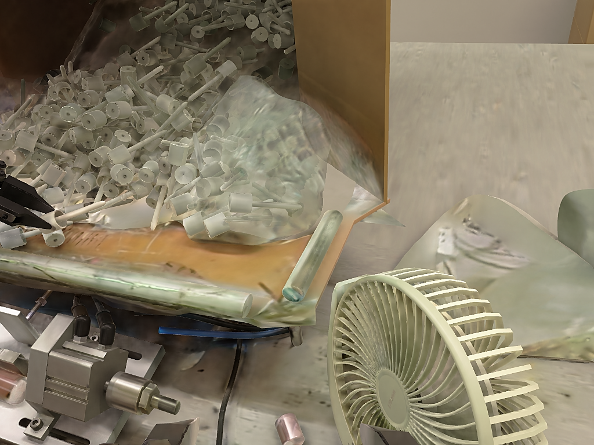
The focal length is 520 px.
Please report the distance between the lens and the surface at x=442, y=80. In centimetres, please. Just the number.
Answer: 111.4
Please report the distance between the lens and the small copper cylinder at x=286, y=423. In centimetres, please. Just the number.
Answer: 46.4
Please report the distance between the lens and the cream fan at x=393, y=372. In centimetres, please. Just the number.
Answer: 34.0
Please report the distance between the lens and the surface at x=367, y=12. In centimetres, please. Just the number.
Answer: 48.0
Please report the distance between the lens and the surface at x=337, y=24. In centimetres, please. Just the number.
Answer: 52.7
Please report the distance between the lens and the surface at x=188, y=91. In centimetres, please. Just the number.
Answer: 65.3
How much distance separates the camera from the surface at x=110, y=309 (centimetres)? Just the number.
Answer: 63.3
